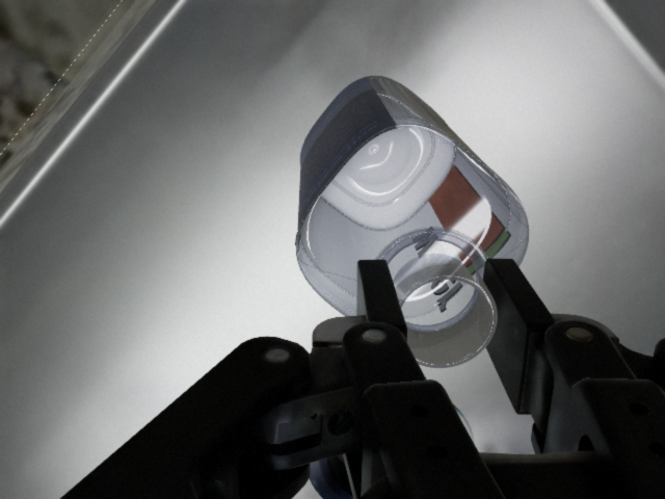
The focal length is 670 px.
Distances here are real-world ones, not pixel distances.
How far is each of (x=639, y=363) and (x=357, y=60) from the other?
262 millimetres

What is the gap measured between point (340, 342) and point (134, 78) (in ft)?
0.878

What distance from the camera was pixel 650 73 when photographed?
35.8 cm

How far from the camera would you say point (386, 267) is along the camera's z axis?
161 mm

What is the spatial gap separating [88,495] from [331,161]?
14.5 centimetres

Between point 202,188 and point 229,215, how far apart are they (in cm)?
2.2

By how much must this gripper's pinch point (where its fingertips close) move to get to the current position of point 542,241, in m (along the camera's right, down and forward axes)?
(0.099, -0.016, 0.224)

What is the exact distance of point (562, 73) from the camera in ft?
1.174

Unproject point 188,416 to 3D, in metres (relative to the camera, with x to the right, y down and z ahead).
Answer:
(-0.022, 0.025, 0.101)

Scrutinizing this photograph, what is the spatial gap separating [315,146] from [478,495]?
0.649 feet

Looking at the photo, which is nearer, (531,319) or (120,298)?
(531,319)

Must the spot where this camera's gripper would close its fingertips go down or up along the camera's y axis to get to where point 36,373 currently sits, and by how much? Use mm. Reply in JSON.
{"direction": "down", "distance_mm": 67}

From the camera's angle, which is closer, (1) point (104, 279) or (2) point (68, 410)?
(1) point (104, 279)

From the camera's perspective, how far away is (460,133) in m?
0.370

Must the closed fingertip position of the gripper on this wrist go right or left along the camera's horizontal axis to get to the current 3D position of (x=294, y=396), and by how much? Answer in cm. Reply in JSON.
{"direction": "left", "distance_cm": 3.2}

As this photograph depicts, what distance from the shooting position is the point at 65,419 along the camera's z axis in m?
0.436

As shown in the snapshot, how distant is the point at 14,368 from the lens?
42.0 cm

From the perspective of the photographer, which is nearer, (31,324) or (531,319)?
(531,319)

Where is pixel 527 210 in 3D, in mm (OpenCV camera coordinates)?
(113, -23, 388)

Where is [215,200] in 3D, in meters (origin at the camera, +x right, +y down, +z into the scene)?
(-0.067, -0.028, 0.381)

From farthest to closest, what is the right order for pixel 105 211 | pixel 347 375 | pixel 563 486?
pixel 105 211 → pixel 347 375 → pixel 563 486

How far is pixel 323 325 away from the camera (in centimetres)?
13.9

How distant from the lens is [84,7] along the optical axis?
18.3 cm

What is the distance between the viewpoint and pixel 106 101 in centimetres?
35.8

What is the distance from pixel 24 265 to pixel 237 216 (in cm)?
13.0

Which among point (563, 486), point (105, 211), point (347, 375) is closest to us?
point (563, 486)

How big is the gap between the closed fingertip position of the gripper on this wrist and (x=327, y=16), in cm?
22.0
